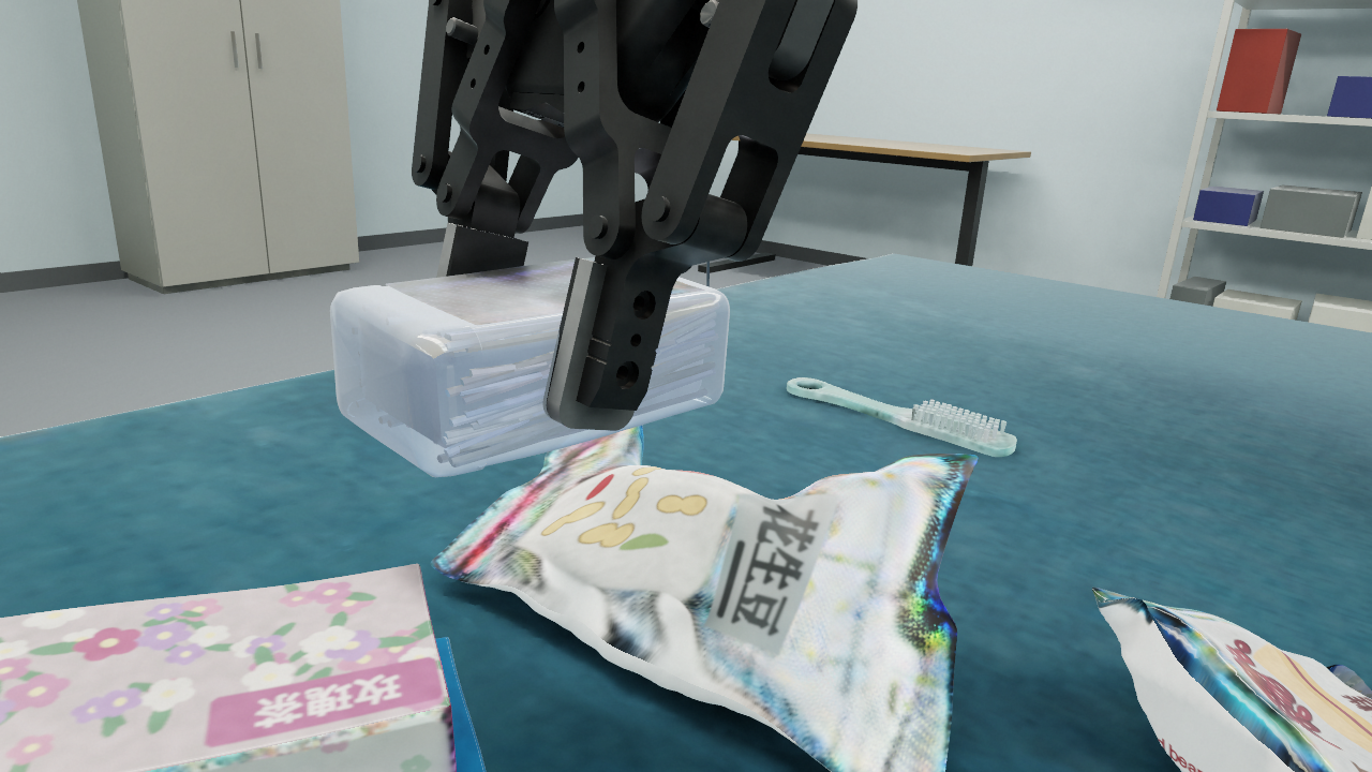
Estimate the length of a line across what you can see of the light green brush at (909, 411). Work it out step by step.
True size ≈ 15.8 cm
Opposite edges: (797, 378), (1016, 444)
Size in pixels = √((1016 - 797)² + (444 - 378)²) = 229 px
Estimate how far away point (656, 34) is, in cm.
18.3
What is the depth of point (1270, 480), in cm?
50.8
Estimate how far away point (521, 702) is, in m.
0.295
